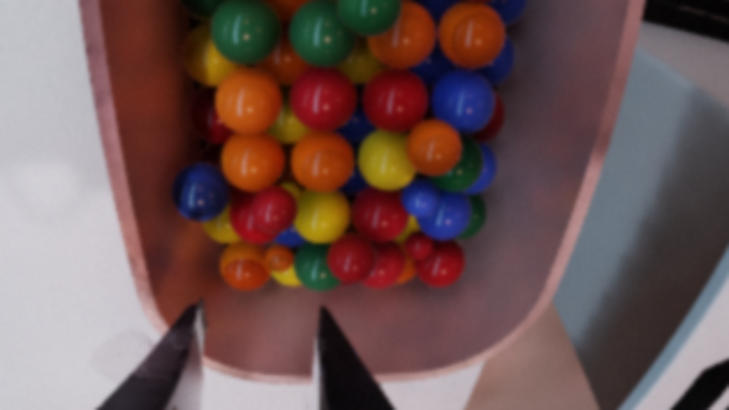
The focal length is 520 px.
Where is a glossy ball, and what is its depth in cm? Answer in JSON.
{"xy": [313, 86], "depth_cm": 12.6}
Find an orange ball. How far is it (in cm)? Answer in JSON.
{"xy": [264, 151], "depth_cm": 13.6}
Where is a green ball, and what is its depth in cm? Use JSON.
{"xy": [246, 17], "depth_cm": 11.6}
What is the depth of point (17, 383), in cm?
24.1
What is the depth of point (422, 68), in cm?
13.3
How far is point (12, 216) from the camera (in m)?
0.183
